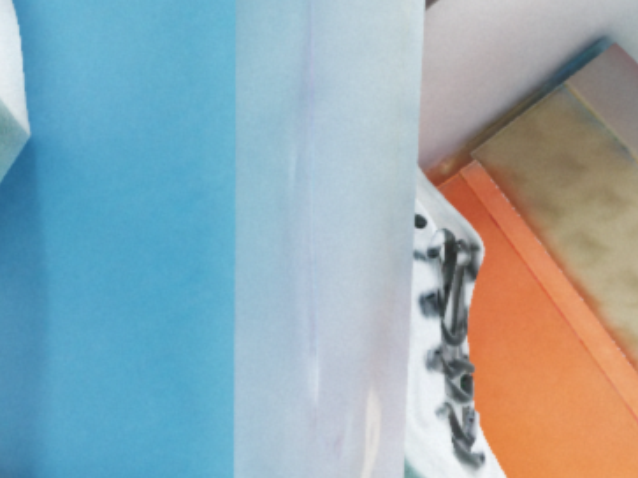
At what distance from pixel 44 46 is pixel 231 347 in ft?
0.12

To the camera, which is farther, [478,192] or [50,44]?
[478,192]

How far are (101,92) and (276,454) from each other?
0.05 m

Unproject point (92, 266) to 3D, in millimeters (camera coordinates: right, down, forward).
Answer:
(-24, 3, 77)

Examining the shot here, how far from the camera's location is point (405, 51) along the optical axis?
21.2cm

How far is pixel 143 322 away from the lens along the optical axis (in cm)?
7.7

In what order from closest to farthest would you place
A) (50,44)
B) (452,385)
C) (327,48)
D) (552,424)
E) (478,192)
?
(50,44)
(327,48)
(452,385)
(552,424)
(478,192)

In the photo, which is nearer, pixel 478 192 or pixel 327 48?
pixel 327 48

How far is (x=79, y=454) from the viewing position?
0.08 m

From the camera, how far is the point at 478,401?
1.741 ft

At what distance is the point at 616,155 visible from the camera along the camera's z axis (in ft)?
1.79

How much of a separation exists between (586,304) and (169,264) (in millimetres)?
487

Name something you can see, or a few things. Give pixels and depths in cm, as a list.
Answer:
- brown shoe box (610,153): 54.7 cm

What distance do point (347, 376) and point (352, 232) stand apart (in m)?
0.03

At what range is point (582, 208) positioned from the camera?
54.5 cm

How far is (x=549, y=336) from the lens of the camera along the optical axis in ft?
1.71

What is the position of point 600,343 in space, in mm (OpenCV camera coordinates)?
(171, 65, 503)

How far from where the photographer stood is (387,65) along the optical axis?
0.578ft
